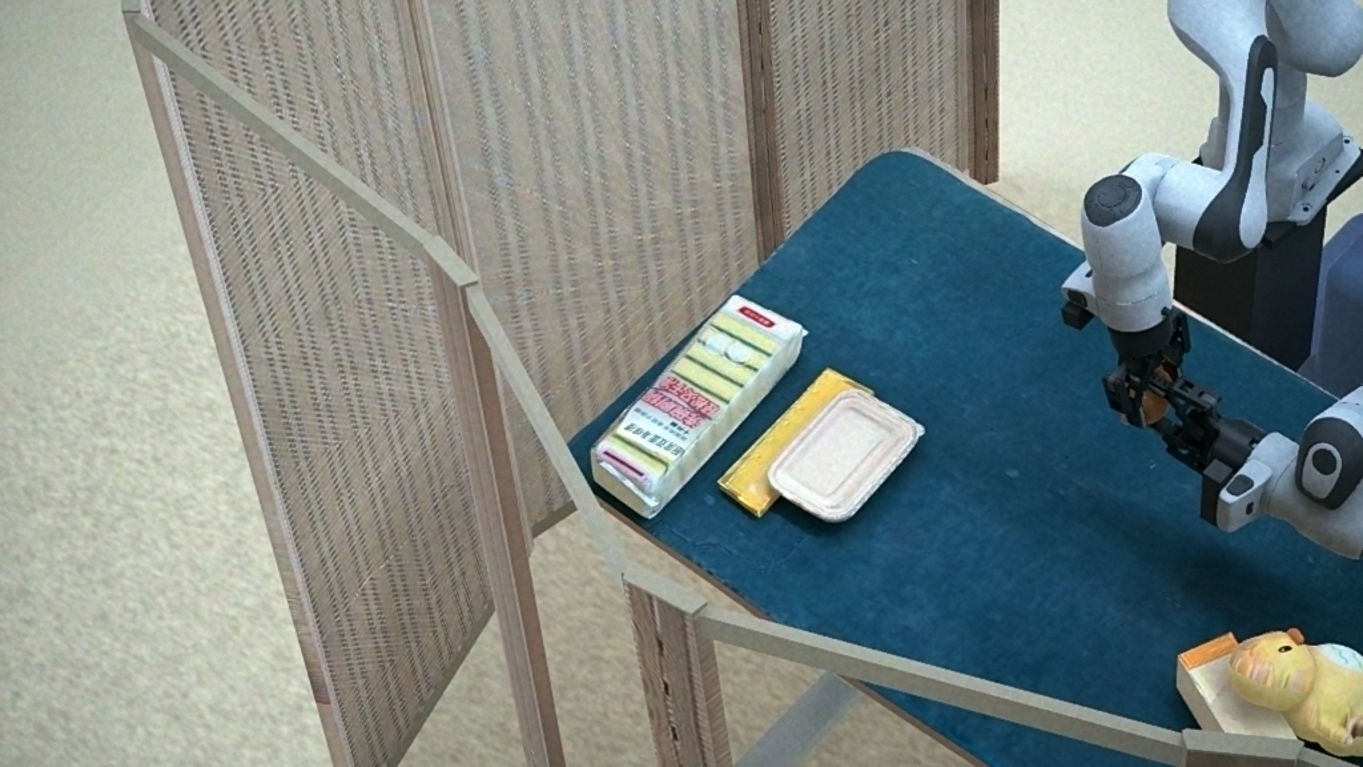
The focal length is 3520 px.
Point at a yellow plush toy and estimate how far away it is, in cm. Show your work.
Pixel: (1309, 678)
Edge pixels: (1288, 723), (1327, 644)
Apparent span = √((1327 - 1288)² + (723 - 644)²) = 88 px
Actual span ≈ 10.9 cm
Depth = focal length · actual span / apparent span = 3520 · 10.9 / 88 = 436.0 cm
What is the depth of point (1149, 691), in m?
4.227
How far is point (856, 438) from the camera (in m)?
4.453
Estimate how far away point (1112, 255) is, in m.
4.028
